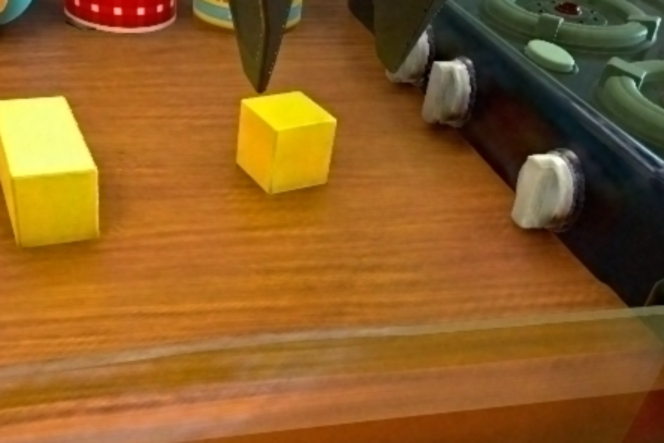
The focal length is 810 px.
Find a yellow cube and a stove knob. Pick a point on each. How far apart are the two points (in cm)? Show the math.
Yellow cube: at (281, 139), depth ~ 31.9 cm
Stove knob: at (542, 174), depth ~ 30.8 cm
Offset in the image plane ~ 9.9 cm
Depth offset = 31.9 - 30.8 = 1.1 cm
Total distance = sqrt(offset in the image plane**2 + depth offset**2) = sqrt(9.9**2 + 1.1**2) = 10.0 cm
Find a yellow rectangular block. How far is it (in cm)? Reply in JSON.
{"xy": [32, 172], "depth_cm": 27.4}
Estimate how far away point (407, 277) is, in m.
0.29
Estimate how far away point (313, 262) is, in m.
0.30
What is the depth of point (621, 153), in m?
0.29
